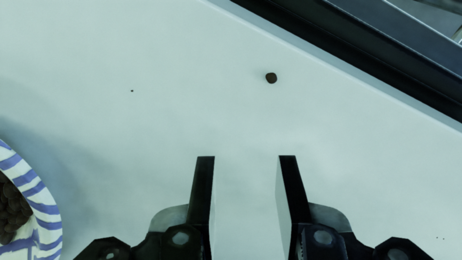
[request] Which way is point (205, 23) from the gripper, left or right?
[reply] It's left for point (205, 23).
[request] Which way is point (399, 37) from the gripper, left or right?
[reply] It's right for point (399, 37).
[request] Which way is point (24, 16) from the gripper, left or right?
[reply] It's left for point (24, 16).
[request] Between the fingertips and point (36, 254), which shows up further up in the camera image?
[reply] In the camera image, the fingertips appear further up.
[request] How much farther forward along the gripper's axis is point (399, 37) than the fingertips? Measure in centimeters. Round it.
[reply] 11cm.
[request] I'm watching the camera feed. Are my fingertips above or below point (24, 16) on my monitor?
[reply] The fingertips appear below point (24, 16) in the picture.
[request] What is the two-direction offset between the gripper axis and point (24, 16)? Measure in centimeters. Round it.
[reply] You'd move 10cm to the left and 5cm up.
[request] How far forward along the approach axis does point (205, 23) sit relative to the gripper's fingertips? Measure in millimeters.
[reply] Point (205, 23) is 59mm ahead.
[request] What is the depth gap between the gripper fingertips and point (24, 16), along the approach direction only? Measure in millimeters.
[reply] I'd say 56mm.
